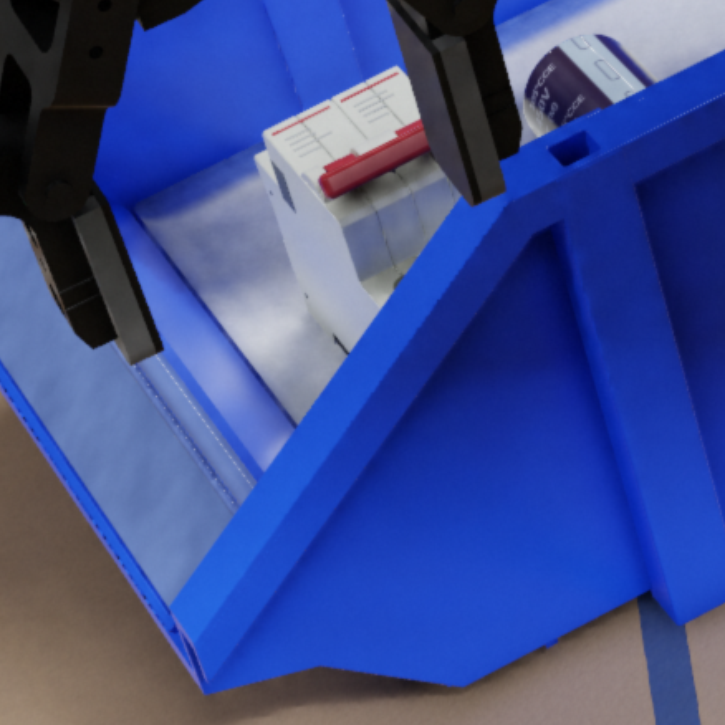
Point 722,206 appears at a camera distance of 0.948 m.
Measured in 3D, the distance from point 384,689 to point 722,206 is 0.141 m.
Point 57,177 lies at a distance from point 20,657 of about 0.295 m.
Judging by eye, point 32,267 is 1.050 m from the camera.
In this photo, of point 12,62 and point 80,702, the one closer to the camera is point 12,62.
Of point 20,657 and point 57,177, the shallower in depth is point 57,177.
The distance from the camera to point 384,689 is 1.003 m.
